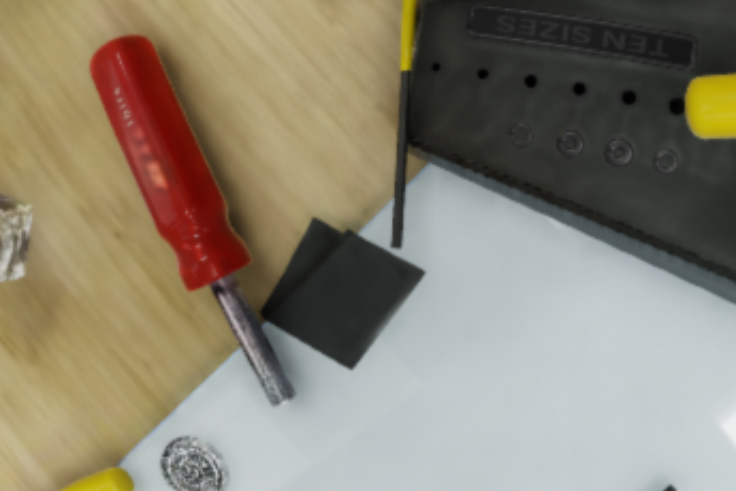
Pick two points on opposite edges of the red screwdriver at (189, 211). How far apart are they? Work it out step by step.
Real size ~ 15.2 cm
Endpoints: (110, 40), (279, 405)
Size in pixels = sqrt((279 - 110)**2 + (405 - 40)**2) = 402 px
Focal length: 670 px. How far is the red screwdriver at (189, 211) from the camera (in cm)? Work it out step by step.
Distance from the camera = focal length * real size / size in pixels = 670 * 15.2 / 402 = 25.3 cm
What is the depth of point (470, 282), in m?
0.244
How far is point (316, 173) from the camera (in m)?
0.257
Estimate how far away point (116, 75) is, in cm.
23.8
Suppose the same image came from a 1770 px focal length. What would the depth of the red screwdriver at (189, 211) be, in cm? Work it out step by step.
Distance from the camera = focal length * real size / size in pixels = 1770 * 15.2 / 402 = 66.9 cm
